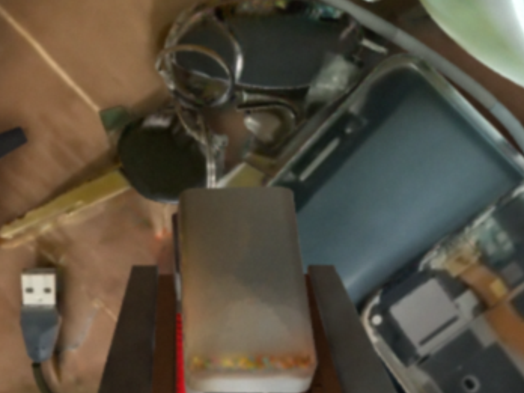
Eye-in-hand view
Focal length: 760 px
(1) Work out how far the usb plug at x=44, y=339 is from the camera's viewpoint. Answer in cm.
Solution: 27.2 centimetres
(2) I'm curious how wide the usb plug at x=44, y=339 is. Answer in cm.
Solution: 1.5 centimetres
